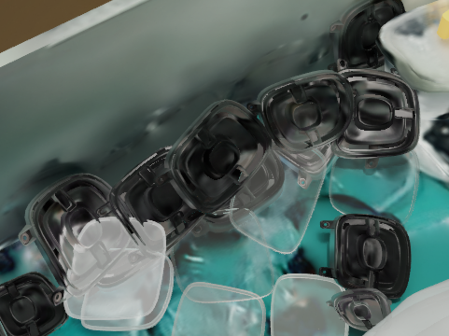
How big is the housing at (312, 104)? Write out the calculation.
Real span ≈ 12.9 cm
Edge pixels: (270, 137), (346, 78)
Span in the image = sqrt((346 - 270)^2 + (137 - 78)^2) = 96 px
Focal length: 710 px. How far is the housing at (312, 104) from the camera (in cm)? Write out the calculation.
Distance from the camera = focal length * real span / span in the image = 710 * 12.9 / 96 = 95.4 cm
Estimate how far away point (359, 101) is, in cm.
100.4
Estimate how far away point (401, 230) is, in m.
0.923
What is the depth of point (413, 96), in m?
1.009
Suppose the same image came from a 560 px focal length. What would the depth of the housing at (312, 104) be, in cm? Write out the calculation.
Distance from the camera = focal length * real span / span in the image = 560 * 12.9 / 96 = 75.2 cm
